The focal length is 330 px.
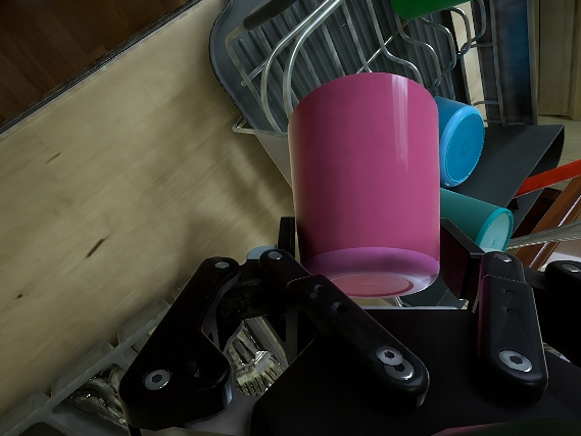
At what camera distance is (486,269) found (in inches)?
4.41

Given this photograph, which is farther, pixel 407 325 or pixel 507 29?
pixel 507 29

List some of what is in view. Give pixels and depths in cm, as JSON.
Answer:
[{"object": "pink cup", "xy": [393, 139], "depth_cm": 13.6}, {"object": "dish rack", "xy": [496, 33], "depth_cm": 41.4}, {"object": "red utensil", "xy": [564, 170], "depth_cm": 38.8}]

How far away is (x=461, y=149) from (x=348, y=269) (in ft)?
1.163

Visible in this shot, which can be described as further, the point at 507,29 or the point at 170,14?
the point at 170,14

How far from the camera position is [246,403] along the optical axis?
0.074 metres

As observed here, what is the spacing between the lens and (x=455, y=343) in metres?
0.084

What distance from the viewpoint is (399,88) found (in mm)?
146

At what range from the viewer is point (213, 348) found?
7.8 cm

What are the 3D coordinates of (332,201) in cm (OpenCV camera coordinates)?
(1.6, -0.6, 13.3)

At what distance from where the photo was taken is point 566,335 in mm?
116

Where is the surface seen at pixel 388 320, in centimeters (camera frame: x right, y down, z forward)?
(2.7, 2.8, 9.2)

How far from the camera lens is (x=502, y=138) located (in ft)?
1.549

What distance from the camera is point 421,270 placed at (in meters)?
0.126

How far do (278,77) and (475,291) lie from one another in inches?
10.37

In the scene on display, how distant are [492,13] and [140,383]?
49.6 cm

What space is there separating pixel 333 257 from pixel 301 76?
25.9 centimetres

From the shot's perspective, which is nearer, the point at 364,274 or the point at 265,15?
the point at 364,274
